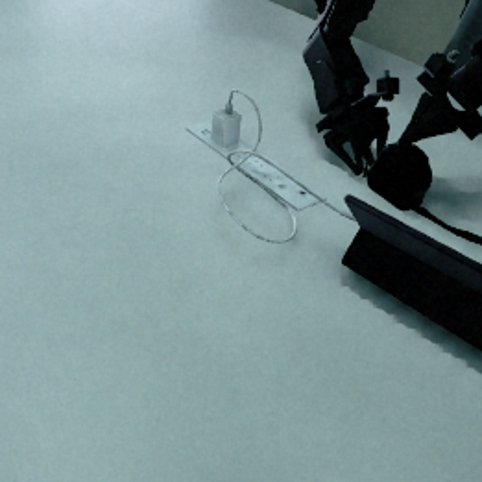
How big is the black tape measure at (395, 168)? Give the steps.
Actual size ≈ 9.3 cm
Edges: (378, 151), (424, 197)
Size in pixels = sqrt((424 - 378)^2 + (197 - 151)^2) = 65 px
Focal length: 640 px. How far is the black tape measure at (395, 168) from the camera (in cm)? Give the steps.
Distance from the camera = focal length * actual size / size in pixels = 640 * 9.3 / 65 = 91.6 cm
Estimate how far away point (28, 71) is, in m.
1.276
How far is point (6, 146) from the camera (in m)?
1.024
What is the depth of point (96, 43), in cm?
142.1
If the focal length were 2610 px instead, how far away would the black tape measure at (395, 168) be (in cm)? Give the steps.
Distance from the camera = focal length * actual size / size in pixels = 2610 * 9.3 / 65 = 373.4 cm
